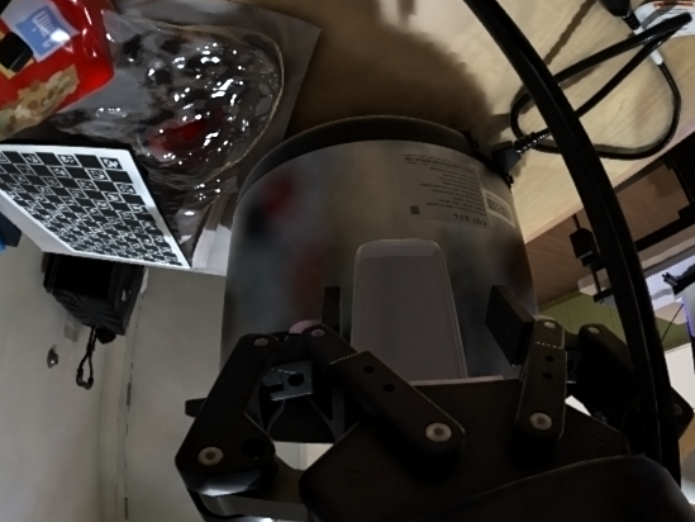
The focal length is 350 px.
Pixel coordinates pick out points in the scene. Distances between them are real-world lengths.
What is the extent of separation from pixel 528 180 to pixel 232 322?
32.1 centimetres

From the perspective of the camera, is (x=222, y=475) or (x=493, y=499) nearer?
(x=493, y=499)

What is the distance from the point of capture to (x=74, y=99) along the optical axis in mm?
160

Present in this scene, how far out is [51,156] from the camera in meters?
0.192

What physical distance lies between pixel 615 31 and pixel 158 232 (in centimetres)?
45.4

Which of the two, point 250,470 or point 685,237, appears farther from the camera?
point 685,237

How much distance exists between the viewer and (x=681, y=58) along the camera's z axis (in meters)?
0.168

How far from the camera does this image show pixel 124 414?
4.609 feet

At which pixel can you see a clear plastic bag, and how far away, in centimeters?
(185, 80), 18.2 centimeters

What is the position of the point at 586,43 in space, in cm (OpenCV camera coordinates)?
(17.7, -15.9, 18.4)

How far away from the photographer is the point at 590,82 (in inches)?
8.51

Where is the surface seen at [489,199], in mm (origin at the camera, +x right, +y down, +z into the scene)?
(98, -42, 229)

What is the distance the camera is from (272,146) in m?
0.283

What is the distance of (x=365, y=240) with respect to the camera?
0.197 meters

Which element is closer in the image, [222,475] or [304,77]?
[222,475]

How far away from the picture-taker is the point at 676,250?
39.5 cm

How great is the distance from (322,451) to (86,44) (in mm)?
2016

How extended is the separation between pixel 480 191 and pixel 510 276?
61 mm
